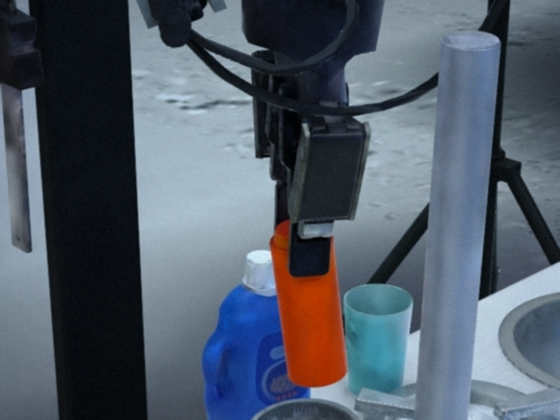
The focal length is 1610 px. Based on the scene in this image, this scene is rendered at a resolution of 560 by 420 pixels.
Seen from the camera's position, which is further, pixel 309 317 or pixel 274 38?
pixel 309 317

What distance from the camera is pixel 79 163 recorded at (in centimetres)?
122.1

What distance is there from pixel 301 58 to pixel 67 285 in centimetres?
49.8

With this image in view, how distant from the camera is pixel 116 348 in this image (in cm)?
130.7

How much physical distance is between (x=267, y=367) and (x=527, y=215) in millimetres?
683

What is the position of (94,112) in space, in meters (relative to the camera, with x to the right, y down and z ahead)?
(-0.140, -0.074, 1.217)

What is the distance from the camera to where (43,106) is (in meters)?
1.190

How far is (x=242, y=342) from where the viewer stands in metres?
1.008

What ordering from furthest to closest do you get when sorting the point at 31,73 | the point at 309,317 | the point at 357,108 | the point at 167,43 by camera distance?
the point at 31,73
the point at 309,317
the point at 357,108
the point at 167,43

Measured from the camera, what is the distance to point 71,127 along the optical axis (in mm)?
1206

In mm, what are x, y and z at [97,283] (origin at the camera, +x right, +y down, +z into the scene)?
(-144, 58, 1271)

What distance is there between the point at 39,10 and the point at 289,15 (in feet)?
1.326

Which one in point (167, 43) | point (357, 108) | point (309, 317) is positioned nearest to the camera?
point (167, 43)

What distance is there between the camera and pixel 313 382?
896 millimetres

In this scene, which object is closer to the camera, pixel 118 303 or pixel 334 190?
pixel 334 190

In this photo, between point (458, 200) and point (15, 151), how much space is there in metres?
0.437

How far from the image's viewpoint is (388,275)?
5.482 ft

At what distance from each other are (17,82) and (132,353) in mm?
365

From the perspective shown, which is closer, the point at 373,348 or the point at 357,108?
the point at 357,108

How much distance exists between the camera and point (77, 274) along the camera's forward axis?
125.3 centimetres

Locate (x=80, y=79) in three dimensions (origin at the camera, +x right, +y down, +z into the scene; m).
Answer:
(-0.148, -0.097, 1.198)

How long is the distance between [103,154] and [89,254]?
0.081 metres

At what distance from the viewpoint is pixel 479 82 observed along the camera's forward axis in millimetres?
676
